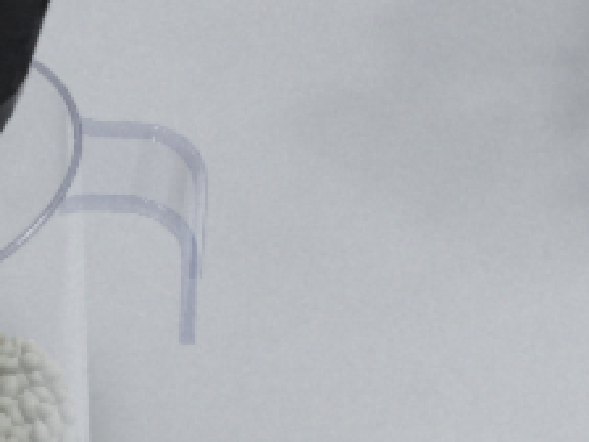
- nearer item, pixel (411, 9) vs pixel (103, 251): pixel (103, 251)
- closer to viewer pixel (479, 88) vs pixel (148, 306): pixel (148, 306)
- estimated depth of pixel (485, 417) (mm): 253
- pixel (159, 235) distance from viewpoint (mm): 293
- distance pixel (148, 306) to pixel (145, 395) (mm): 26
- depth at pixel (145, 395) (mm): 255
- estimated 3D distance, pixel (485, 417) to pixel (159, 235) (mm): 85
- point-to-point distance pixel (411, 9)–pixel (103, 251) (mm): 129
